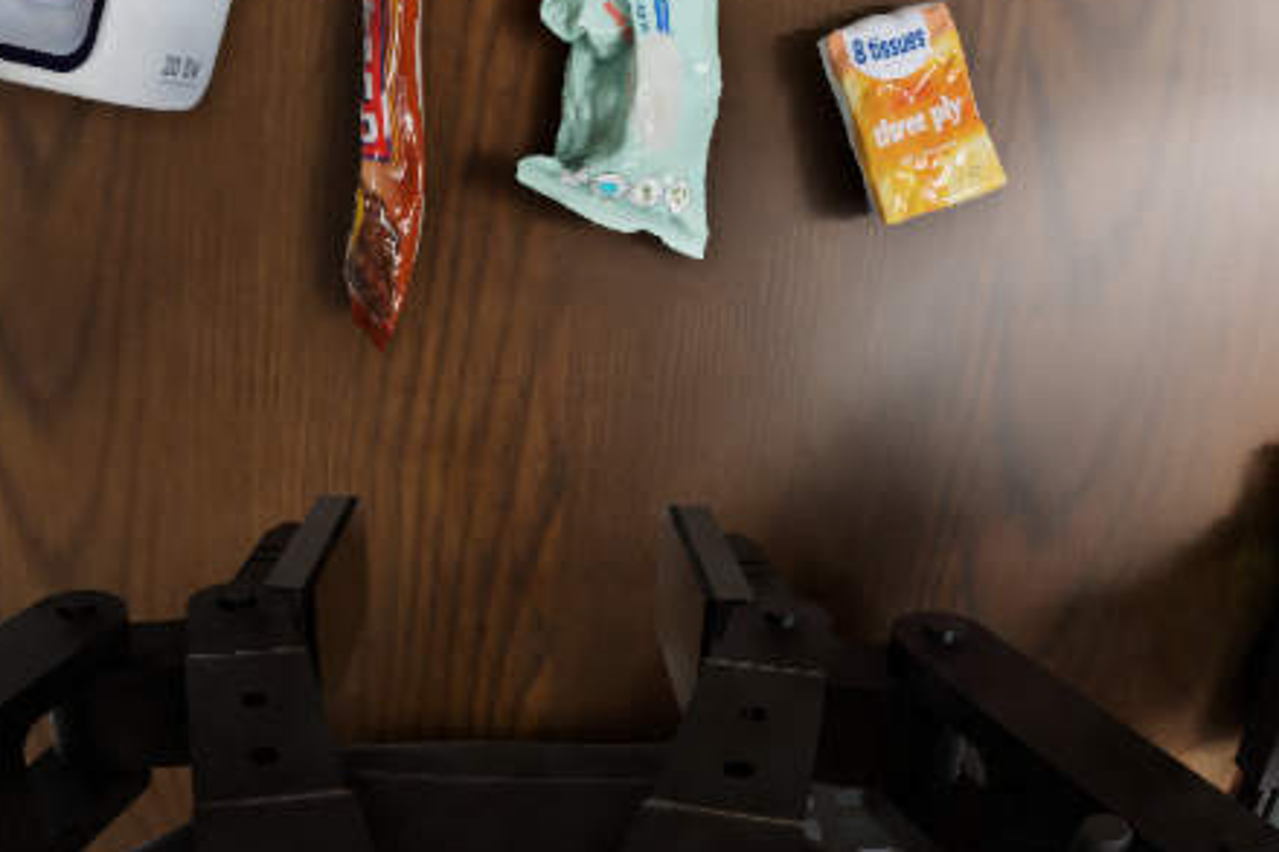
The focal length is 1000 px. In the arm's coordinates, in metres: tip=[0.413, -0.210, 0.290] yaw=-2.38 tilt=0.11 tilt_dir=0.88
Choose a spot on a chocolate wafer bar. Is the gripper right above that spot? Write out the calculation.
Chocolate wafer bar: at (393, 109)
Where the gripper would land: (594, 295)
Gap right in the image ≈ -0.075 m
Gap up in the image ≈ 0.072 m
Image right, in the arm's axes = (cos(yaw), sin(yaw)) = (cos(-2.38), sin(-2.38)) = (-0.724, -0.690)
Image up, in the arm's axes = (-sin(yaw), cos(yaw)) = (0.690, -0.724)
Move = gap right × image right + gap up × image up = -0.075 × (-0.724, -0.690) + 0.072 × (0.690, -0.724) = (0.104, 0.000) m
Target = tip + move = (0.413, -0.210) + (0.104, 0.000) = (0.517, -0.210) m
Length of the move = √(0.104² + 0.000²) = 0.104 m
Lined up (within 0.02 m)? 0.104 ≥ 0.02, so no
